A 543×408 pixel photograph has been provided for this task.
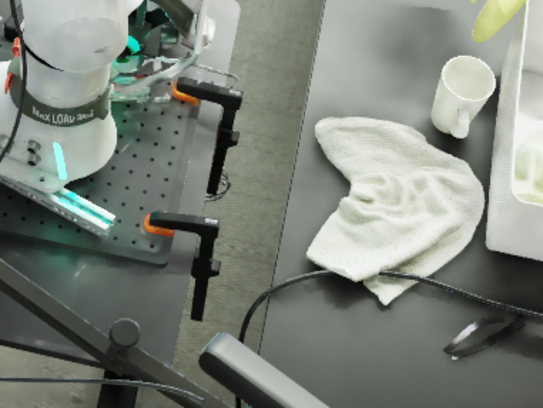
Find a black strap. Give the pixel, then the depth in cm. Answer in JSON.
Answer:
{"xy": [473, 327], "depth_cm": 167.5}

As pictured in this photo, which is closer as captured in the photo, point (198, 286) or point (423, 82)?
point (198, 286)

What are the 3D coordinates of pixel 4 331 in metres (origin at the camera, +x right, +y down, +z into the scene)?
(-0.340, 0.163, 1.505)

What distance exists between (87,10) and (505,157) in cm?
71.5

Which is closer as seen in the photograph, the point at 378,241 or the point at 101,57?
the point at 101,57

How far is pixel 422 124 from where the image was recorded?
1.84 m

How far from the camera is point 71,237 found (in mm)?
1572

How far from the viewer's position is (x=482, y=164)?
1822 millimetres

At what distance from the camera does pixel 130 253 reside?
1.57 meters

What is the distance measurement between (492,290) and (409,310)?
132 mm

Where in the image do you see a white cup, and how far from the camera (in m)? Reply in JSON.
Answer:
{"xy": [451, 114], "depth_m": 1.786}

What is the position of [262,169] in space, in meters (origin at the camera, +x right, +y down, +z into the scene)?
(-0.019, -0.078, 2.627)

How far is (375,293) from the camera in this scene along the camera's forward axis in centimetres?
167.2

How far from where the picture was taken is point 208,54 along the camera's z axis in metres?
1.77

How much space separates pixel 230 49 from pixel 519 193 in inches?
19.04

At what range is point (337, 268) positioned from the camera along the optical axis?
1654mm

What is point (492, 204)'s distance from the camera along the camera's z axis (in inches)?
68.67

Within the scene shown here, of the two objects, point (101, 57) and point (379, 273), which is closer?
point (101, 57)

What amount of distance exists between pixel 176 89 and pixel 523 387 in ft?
2.12
